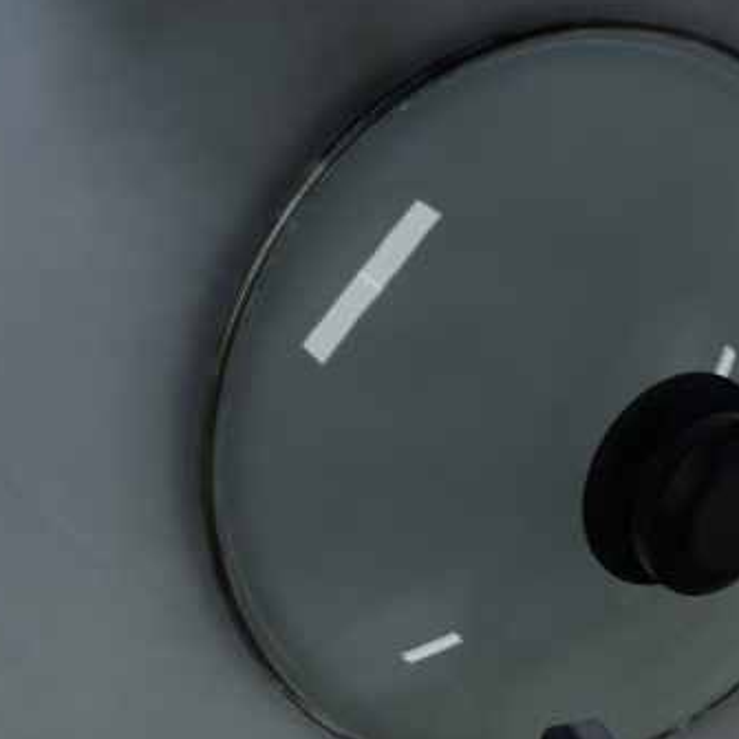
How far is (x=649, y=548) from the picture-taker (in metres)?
0.15

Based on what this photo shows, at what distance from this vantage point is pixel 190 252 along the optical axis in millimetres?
169

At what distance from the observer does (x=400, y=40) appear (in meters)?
0.17

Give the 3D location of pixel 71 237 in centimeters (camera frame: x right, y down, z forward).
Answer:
(-7.7, -3.3, 16.2)

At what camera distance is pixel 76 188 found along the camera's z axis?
0.16 m

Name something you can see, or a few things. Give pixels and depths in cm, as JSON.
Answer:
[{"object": "glass lid", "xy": [594, 387], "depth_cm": 16.1}]

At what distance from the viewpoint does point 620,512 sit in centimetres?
16.2

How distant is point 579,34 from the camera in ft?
0.53

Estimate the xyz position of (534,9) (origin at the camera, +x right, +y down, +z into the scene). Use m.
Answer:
(0.049, -0.098, 0.169)

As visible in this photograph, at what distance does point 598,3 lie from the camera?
0.564ft

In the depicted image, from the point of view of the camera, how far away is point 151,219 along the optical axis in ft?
0.54

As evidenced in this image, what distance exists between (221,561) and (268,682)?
55 millimetres
